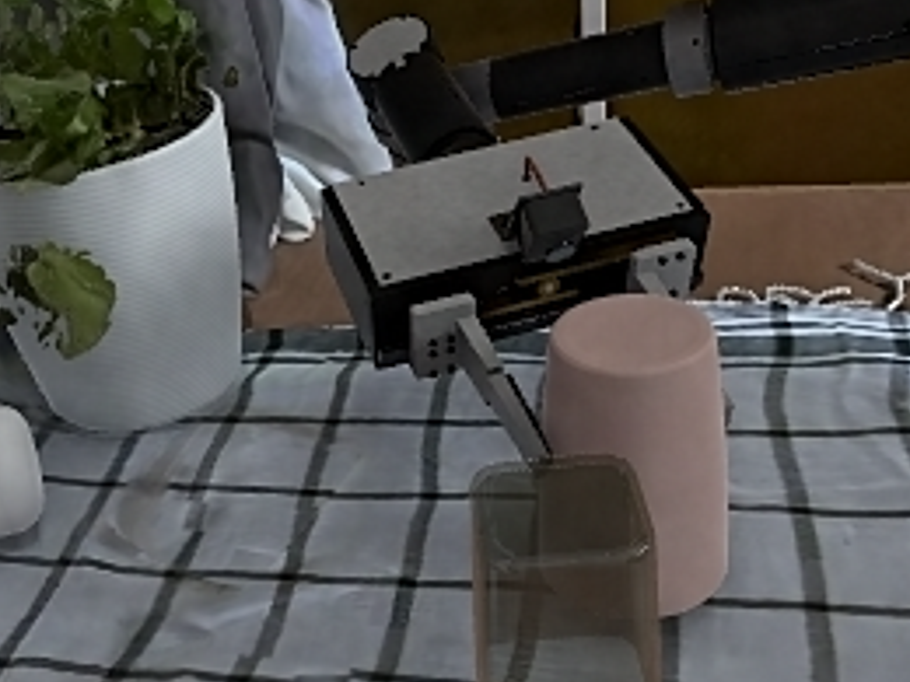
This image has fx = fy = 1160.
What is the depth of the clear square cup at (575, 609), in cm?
37.0
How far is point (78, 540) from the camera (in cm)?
56.0
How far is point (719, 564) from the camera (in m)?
0.450
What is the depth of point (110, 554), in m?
0.550
